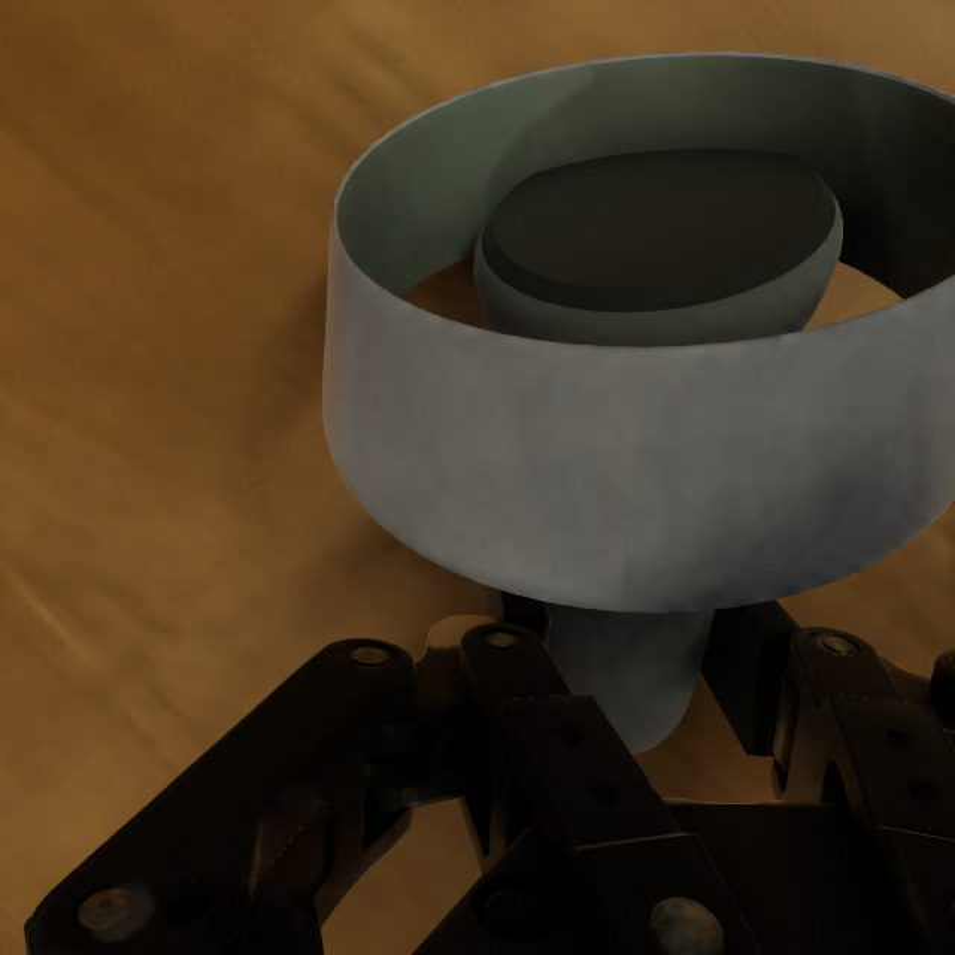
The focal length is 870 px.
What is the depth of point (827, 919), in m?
0.080
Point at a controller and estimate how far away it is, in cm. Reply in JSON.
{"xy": [766, 436], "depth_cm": 8.0}
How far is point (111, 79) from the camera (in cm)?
19.2
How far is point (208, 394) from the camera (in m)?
0.199
